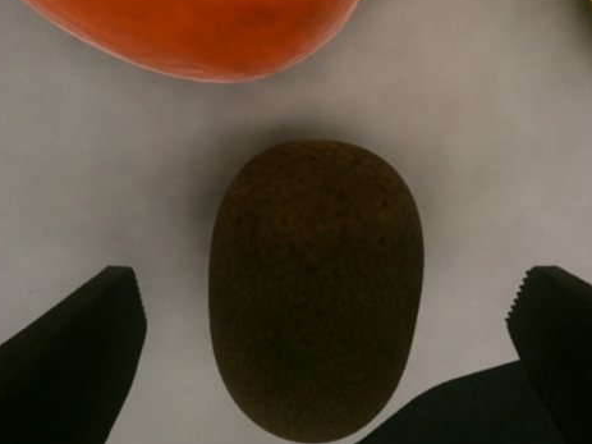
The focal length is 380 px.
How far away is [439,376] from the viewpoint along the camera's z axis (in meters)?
0.16

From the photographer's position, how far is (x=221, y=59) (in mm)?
63

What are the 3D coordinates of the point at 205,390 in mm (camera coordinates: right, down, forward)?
(-35, 65, 148)

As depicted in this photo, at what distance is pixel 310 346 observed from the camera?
7.5 centimetres

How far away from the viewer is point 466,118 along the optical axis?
0.12 metres

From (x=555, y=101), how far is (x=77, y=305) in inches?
5.47

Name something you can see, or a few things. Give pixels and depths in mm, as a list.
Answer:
- brown kiwi (344, 312): 72 mm

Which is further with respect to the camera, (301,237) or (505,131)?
(505,131)

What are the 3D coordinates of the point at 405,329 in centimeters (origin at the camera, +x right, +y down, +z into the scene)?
(2.4, 2.3, 8.3)

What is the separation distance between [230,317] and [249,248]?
17mm

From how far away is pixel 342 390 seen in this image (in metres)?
0.08

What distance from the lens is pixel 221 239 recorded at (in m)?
0.08

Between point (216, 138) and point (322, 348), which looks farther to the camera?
point (216, 138)

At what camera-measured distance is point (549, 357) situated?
83mm

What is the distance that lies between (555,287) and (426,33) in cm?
7.2

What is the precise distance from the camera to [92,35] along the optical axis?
0.199 ft

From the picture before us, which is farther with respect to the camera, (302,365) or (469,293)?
(469,293)

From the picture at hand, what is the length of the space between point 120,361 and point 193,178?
0.05 meters
